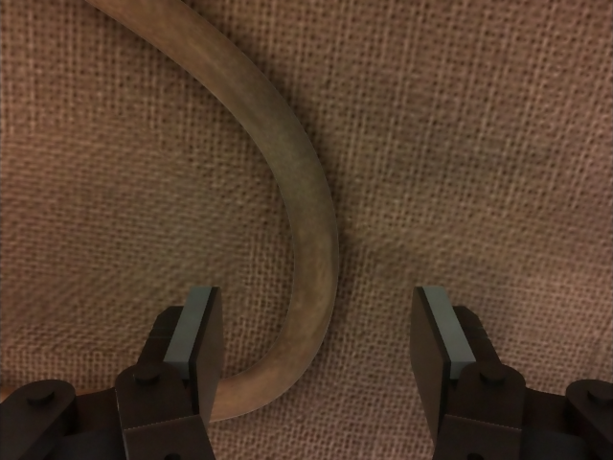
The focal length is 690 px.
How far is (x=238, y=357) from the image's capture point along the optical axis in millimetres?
224

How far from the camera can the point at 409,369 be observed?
0.727 feet

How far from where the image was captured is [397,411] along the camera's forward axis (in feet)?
0.745

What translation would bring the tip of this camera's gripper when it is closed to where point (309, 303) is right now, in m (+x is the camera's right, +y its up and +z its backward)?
(-0.002, 0.003, -0.026)

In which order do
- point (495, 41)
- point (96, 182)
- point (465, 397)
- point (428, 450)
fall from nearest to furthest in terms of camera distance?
point (465, 397) < point (495, 41) < point (96, 182) < point (428, 450)

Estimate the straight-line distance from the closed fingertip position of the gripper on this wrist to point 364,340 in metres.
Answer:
0.050

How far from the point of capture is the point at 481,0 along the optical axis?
174 mm

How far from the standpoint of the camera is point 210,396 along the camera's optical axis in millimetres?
156

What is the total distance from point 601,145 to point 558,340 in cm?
6.4

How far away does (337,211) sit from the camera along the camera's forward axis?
0.202 m

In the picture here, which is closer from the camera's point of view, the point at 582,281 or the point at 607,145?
the point at 607,145

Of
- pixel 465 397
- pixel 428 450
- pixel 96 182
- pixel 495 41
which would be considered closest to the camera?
pixel 465 397

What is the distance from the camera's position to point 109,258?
20.9 centimetres

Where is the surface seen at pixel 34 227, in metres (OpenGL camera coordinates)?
(-0.080, 0.001, -0.203)

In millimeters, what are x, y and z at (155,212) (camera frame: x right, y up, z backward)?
(-44, 5, -202)

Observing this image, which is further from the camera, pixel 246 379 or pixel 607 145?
pixel 246 379

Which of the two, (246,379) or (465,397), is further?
(246,379)

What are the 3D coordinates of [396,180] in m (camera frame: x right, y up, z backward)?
(0.025, 0.014, -0.197)

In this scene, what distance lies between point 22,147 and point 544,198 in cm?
14.6

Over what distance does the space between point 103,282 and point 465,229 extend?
110mm

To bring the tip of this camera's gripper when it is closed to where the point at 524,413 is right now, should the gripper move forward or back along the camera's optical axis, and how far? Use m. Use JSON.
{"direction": "back", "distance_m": 0.044}

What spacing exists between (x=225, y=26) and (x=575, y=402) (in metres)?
0.124

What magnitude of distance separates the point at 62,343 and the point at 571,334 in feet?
0.525

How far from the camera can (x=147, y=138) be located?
0.635 ft

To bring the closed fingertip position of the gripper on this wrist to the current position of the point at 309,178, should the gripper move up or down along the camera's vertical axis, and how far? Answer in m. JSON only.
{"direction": "up", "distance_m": 0.038}

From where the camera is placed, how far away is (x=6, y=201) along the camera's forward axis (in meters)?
0.199
